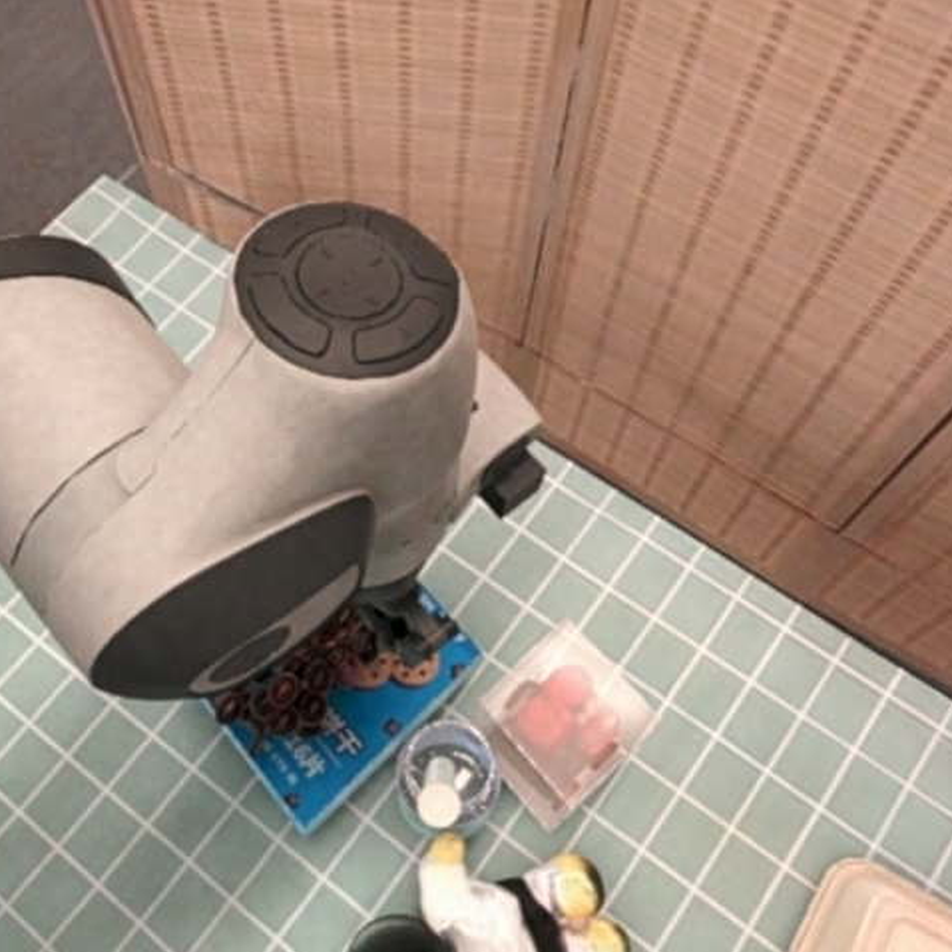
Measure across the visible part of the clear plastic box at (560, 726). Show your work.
Actual span ≈ 8.5 cm
Opposite edges: (506, 669), (607, 776)
Span in pixels = √((607 − 506)² + (776 − 669)²) = 147 px
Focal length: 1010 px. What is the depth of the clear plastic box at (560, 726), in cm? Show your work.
Depth = focal length × actual span ÷ span in pixels = 1010 × 8.5 ÷ 147 = 58.4 cm
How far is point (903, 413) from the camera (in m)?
1.077
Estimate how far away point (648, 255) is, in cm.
115.1
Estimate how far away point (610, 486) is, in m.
0.779
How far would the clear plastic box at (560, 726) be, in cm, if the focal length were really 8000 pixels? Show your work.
Depth = focal length × actual span ÷ span in pixels = 8000 × 8.5 ÷ 147 = 462.6 cm
